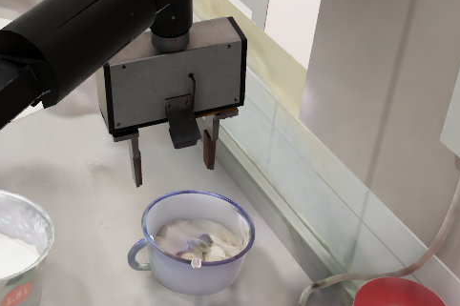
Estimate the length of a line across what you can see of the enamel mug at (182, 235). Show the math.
Real size ≈ 12.6 cm
Endpoints: (141, 217), (242, 263)
Apparent size = √((242 − 141)² + (263 − 217)²) = 111 px
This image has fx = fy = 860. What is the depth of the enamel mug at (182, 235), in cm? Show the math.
Depth = focal length × real size ÷ apparent size = 860 × 12.6 ÷ 111 = 97.6 cm
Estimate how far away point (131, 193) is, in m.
1.133
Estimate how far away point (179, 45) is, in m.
0.805
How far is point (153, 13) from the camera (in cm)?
63.6
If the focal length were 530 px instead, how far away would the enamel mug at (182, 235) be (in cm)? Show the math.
Depth = focal length × real size ÷ apparent size = 530 × 12.6 ÷ 111 = 60.2 cm
